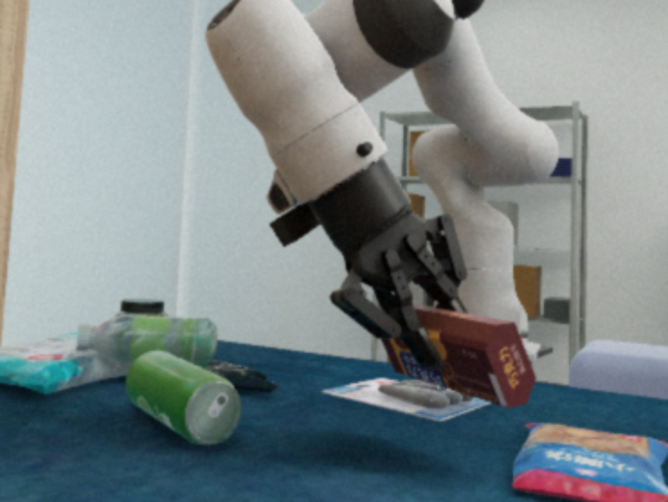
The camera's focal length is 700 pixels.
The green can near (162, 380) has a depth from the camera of 63 centimeters.
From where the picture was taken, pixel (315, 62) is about 54 centimeters away.
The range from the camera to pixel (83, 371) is 78 centimeters.
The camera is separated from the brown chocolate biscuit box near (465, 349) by 56 centimeters.
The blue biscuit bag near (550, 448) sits 60 centimeters from the camera.
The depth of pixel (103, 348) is 80 centimeters.
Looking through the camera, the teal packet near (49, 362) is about 75 centimeters away.
